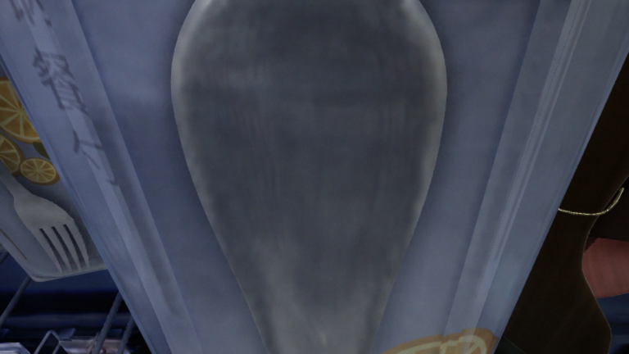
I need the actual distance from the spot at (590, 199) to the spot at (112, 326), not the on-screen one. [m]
0.811 m.
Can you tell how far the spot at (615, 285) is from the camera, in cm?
24.9 cm.
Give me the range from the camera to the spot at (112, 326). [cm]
73.1 cm.
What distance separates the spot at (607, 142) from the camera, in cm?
11.0 cm.
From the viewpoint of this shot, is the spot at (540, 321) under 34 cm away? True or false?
True.
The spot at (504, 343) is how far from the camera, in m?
0.077 m.
